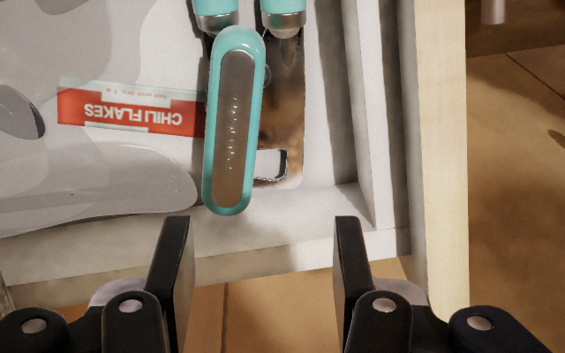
Compared to the teal utensil at (247, 85), how much farther from the lens is the red spice packet at (152, 113)? Answer in a sentence. Along the viewing axis, the red spice packet at (152, 113) lies beyond the teal utensil at (247, 85) by 47 millimetres.
Compared to pixel (402, 216), how much farther from the lens is pixel (279, 319)? Answer in a sentence. Along the viewing axis, pixel (279, 319) lies beyond pixel (402, 216) by 179 millimetres.
Compared to pixel (87, 319), how much farther from the lens is pixel (367, 130)? Answer in a sentence. Along the viewing axis, pixel (367, 130) lies beyond pixel (87, 319) by 146 millimetres.
Compared to pixel (131, 125), how much farther from the lens is pixel (474, 107)? Answer in a sentence. Along the viewing axis, pixel (474, 107) lies beyond pixel (131, 125) by 467 millimetres.
distance the teal utensil at (247, 85) and pixel (87, 319)
Answer in a sentence. The Euclidean distance from the teal utensil at (247, 85) to pixel (87, 319) measures 159 millimetres.
Not the pixel distance, the real one: how far is pixel (131, 125) from the red spice packet at (152, 113)? Answer in a sentence. The distance of pixel (131, 125) from the red spice packet at (152, 113) is about 13 millimetres.
Pixel (402, 216) and pixel (367, 130): distance? Answer in a sentence. A string stretched from pixel (402, 216) to pixel (367, 130) would measure 48 millimetres.
